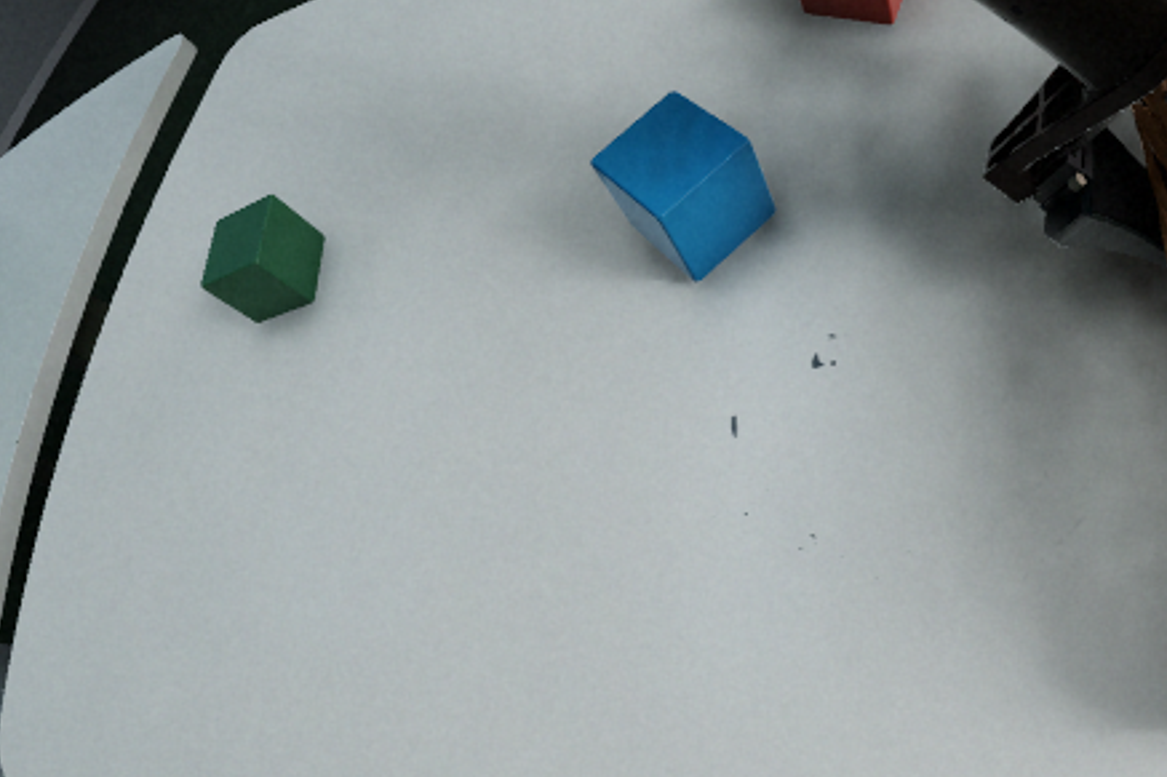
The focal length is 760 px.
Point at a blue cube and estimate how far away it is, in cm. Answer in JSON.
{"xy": [711, 198], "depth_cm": 28.4}
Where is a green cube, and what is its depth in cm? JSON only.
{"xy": [265, 271], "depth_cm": 39.3}
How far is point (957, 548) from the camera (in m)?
0.233
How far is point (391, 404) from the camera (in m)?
0.369
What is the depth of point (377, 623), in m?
0.326
